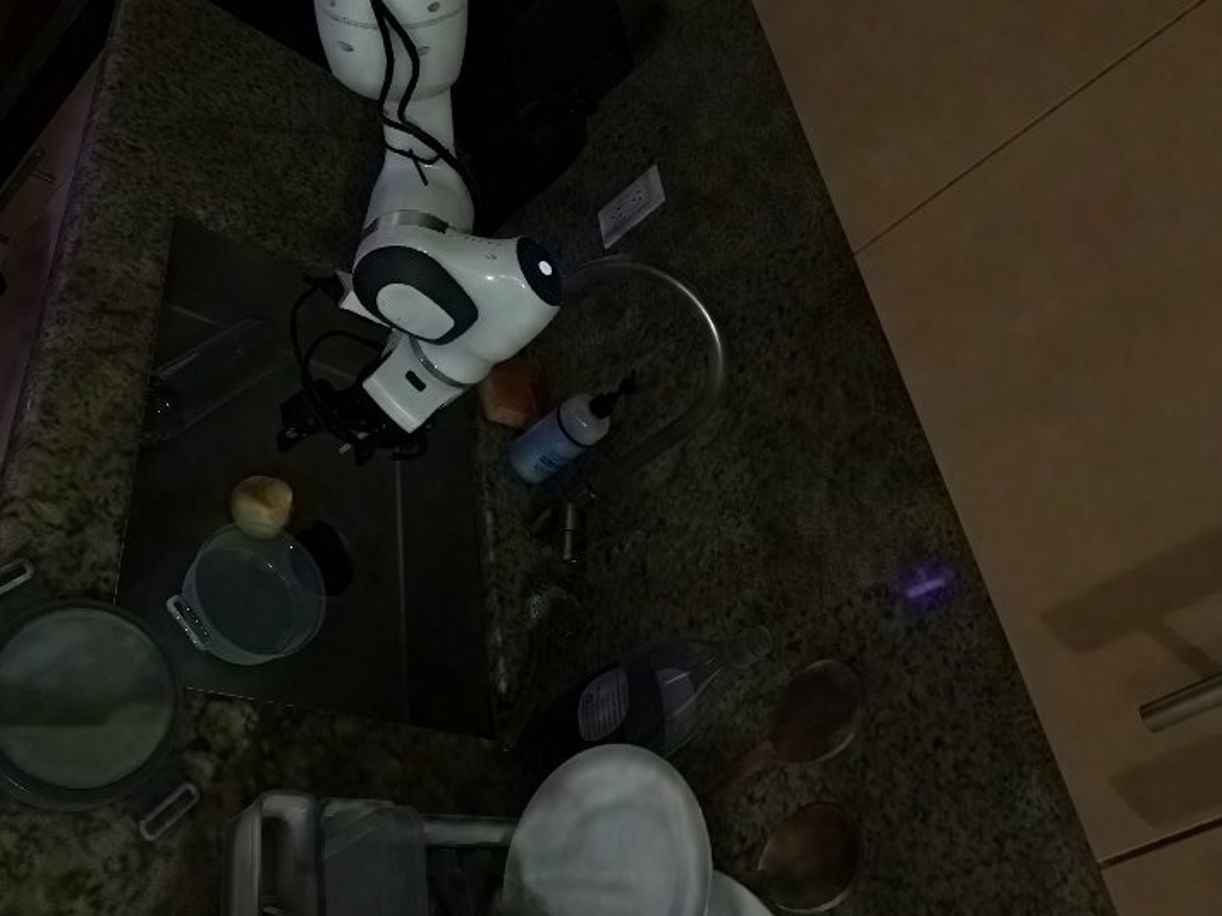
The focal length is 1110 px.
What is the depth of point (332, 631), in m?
1.199
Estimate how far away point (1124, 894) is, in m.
0.499
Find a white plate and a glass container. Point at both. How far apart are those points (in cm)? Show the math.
White plate: pixel (624, 897), depth ≈ 86.9 cm
Glass container: pixel (250, 624), depth ≈ 113.0 cm
Gap across the image ≈ 41.1 cm
Depth gap = 113.0 - 86.9 = 26.1 cm
Total distance = sqrt(gap across the image^2 + depth gap^2) = sqrt(41.1^2 + 26.1^2) = 48.7 cm
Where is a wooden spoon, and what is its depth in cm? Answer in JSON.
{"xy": [822, 708], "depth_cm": 91.7}
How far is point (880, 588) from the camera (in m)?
0.998
